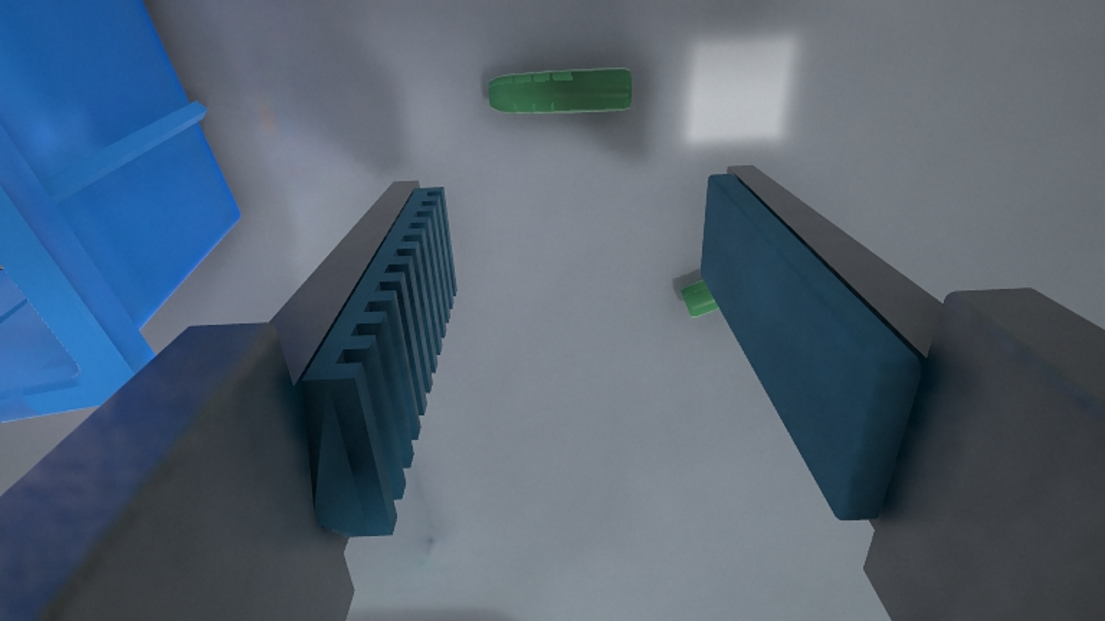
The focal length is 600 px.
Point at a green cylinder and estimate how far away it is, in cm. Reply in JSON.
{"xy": [548, 88], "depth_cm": 10.0}
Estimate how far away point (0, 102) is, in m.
0.070
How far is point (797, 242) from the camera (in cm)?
6.2
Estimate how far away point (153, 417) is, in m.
0.031
